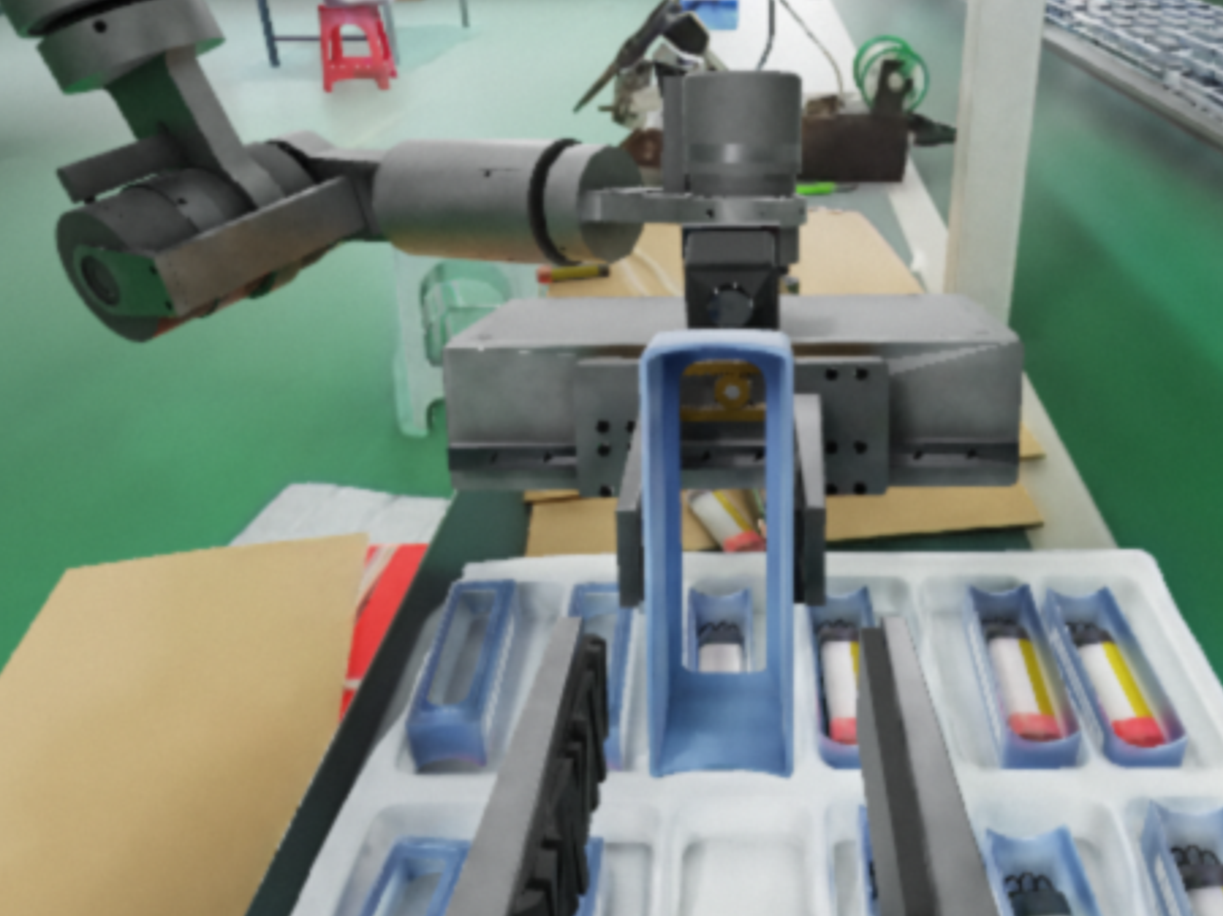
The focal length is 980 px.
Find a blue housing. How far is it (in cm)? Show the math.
Location: (686, 710)
Edge pixels: (716, 328), (716, 768)
Size in the image = 768 - 328 = 440 px
Physical size: about 8.4 cm
Depth = focal length * physical size / size in the image = 980 * 8.4 / 440 = 18.7 cm
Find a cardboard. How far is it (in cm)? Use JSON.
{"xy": [50, 865], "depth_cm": 65.1}
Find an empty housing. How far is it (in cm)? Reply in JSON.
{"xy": [479, 710], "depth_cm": 34.9}
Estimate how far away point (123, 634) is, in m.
0.848
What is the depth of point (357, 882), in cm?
30.1
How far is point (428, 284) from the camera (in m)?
1.917
